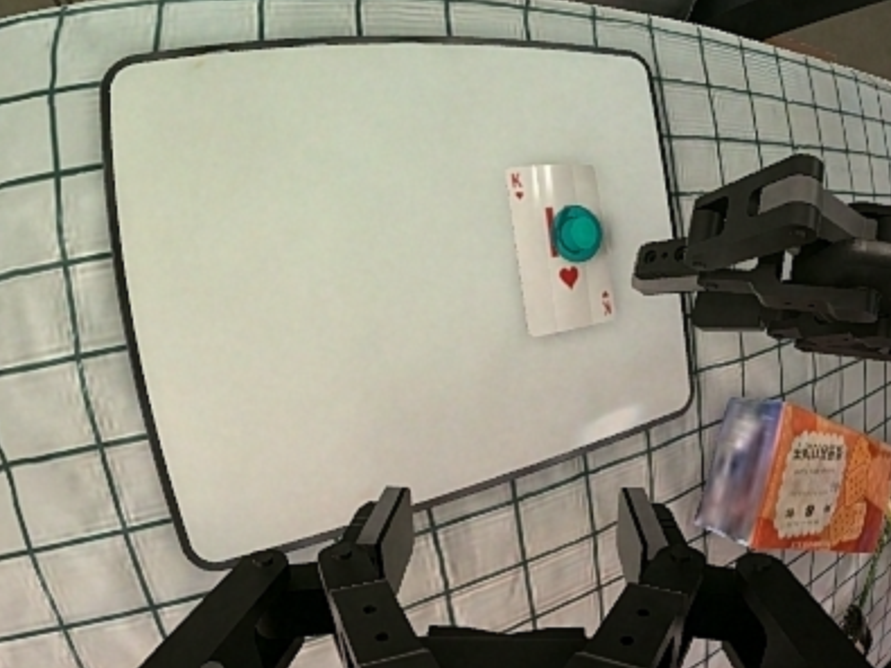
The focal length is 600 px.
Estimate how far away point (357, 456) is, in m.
0.259
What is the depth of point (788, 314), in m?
0.248
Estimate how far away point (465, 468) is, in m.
0.287
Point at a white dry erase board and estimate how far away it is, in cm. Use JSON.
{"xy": [332, 366], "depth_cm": 25.1}
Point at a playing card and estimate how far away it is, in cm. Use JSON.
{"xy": [558, 285], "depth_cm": 30.5}
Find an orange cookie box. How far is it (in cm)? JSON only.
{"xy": [759, 484], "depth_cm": 35.3}
